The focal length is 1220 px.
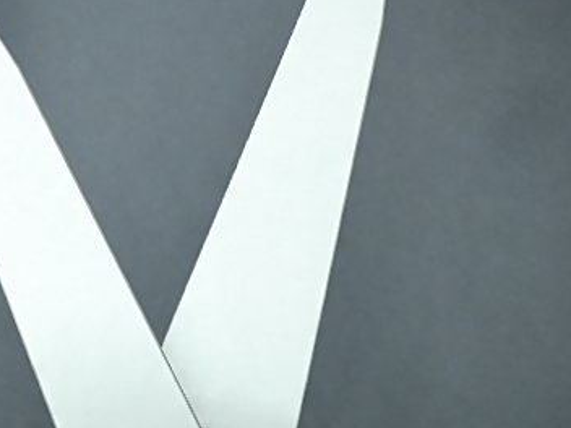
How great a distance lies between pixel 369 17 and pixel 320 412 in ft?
0.281

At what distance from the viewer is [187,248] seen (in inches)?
7.55

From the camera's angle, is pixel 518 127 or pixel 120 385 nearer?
pixel 120 385

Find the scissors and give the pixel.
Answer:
[137, 407]

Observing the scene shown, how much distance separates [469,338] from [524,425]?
0.016 m

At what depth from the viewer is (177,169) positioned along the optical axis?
0.633 ft

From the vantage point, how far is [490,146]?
0.198 meters

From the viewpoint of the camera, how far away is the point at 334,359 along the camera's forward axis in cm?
19.2

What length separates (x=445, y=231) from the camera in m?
0.196

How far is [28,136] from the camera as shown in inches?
4.55

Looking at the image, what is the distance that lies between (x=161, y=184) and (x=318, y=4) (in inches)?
3.01

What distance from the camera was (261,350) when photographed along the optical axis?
116mm

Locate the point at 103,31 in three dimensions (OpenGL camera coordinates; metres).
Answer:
(-0.029, 0.029, -0.194)

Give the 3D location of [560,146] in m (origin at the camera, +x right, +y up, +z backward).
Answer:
(0.043, 0.011, -0.199)

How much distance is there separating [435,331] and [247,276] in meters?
0.083

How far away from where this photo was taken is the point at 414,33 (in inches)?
7.83
